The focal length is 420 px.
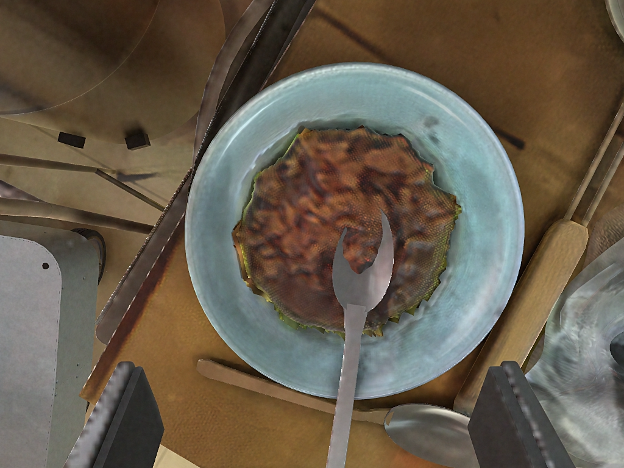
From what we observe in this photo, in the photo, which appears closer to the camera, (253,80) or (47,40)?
(253,80)

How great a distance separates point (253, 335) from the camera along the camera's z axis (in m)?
0.232

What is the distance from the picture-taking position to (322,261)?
9.77 inches

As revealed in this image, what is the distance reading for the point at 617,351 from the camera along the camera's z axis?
264mm

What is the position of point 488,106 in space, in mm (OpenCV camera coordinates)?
(109, -79, 261)

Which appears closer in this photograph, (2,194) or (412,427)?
(412,427)

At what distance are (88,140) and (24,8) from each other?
780 mm

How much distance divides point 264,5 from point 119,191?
0.923m

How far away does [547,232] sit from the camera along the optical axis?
0.879ft

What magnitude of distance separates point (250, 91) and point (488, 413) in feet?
0.790

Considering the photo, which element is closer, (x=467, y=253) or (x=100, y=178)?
(x=467, y=253)

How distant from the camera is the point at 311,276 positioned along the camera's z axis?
0.824 ft

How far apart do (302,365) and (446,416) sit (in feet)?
0.383

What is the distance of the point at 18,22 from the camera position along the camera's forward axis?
0.378m

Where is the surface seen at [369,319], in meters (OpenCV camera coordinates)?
(0.035, 0.052, 0.258)

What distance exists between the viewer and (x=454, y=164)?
236mm

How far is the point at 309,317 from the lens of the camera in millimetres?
257
